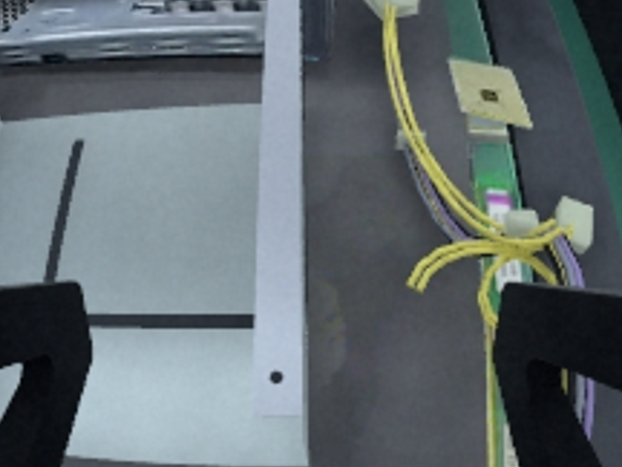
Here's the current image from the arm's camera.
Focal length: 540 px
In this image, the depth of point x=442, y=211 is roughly 18.0 cm.
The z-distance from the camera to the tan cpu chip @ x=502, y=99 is 22.8 cm.
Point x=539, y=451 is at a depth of 6.5 cm.
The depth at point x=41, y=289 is 6.9 cm.
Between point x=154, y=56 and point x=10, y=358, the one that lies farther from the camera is point x=154, y=56.
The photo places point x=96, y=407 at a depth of 16.4 cm.
